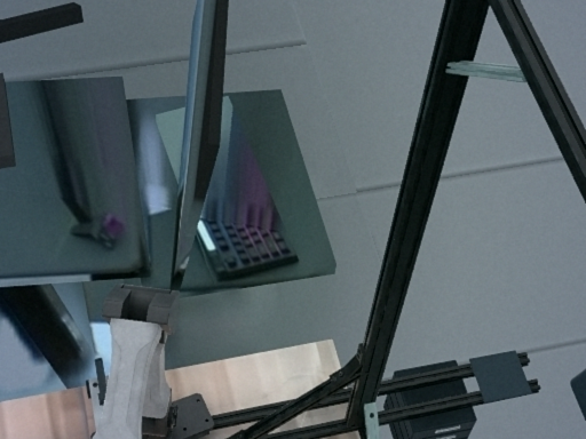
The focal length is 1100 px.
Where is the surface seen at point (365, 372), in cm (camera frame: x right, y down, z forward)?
(11.4, 24.0, 173.2)

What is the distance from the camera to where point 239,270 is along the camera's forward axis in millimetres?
1992

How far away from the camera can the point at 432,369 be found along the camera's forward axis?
199.9cm

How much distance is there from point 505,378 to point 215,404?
1.701 feet

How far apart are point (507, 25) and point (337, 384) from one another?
88.3 cm

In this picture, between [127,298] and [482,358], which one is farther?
[482,358]

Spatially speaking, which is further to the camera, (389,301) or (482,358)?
(482,358)

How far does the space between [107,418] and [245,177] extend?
764mm

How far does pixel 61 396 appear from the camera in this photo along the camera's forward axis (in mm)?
1921

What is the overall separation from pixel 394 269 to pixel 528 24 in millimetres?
570

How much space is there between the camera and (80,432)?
1.89m

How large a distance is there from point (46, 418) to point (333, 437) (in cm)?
49.6

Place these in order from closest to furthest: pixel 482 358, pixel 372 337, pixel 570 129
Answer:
pixel 570 129 < pixel 372 337 < pixel 482 358

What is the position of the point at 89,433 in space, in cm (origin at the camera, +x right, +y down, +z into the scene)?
(-34.8, 36.7, 188.5)

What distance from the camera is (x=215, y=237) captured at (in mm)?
2029

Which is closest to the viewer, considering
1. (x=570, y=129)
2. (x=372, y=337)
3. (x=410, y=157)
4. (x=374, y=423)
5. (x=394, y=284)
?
(x=570, y=129)

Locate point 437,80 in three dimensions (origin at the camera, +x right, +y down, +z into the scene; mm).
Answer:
(153, -147, 1166)

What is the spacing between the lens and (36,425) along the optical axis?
1887mm

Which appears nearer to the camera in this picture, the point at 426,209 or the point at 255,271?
the point at 426,209

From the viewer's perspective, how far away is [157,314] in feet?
4.84

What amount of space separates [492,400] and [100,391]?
27.00 inches

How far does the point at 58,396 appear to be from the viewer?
1921 mm

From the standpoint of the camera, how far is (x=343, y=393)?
1.94m
